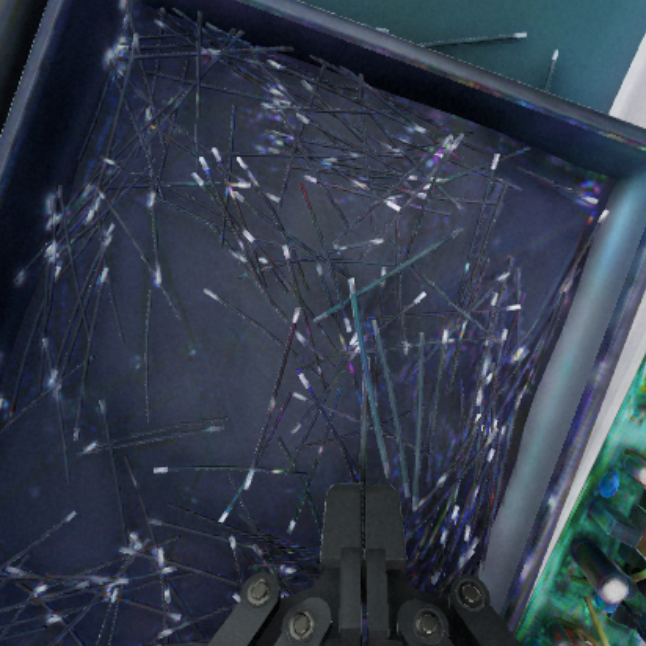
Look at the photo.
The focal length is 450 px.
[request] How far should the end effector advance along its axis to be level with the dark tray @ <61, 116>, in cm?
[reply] 5.3
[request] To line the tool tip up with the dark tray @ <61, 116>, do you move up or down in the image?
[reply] up
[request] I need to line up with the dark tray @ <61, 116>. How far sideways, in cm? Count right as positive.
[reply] -8.4
